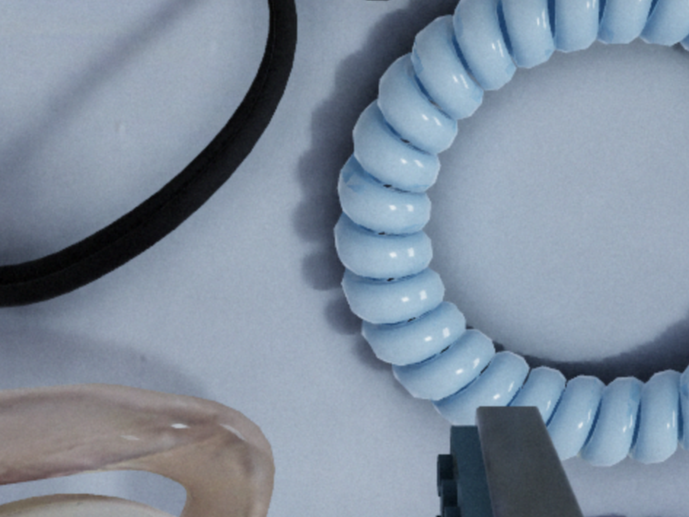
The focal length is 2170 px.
how far away is pixel [53, 261] from the camera in this shot
Use centimetres. Format: JSON
Answer:
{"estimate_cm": 21.4}
Find the distance between the blue coil hair tie at pixel [618, 420] and the camera. Use centimetres. Format: JSON
Answer:
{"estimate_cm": 22.7}
Estimate how far from the lens pixel [498, 513] is. Use centimetres. Format: JSON
Answer:
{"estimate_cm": 15.0}
Camera distance of pixel [632, 241] (centimetres)? Format: JSON
Answer:
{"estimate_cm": 23.0}
What's the distance from my viewpoint to pixel [310, 24] (centimetres)? Format: JSON
Answer:
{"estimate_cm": 22.2}
Camera distance of pixel [324, 44] (centimetres)? Format: JSON
Answer:
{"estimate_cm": 22.3}
So how far away from us is pixel [93, 93] in this picture (centimetres)? Format: JSON
Answer:
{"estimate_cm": 22.5}
What distance is pixel [625, 22] from the camera at (centimetres)? Format: JSON
Answer:
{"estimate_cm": 21.1}
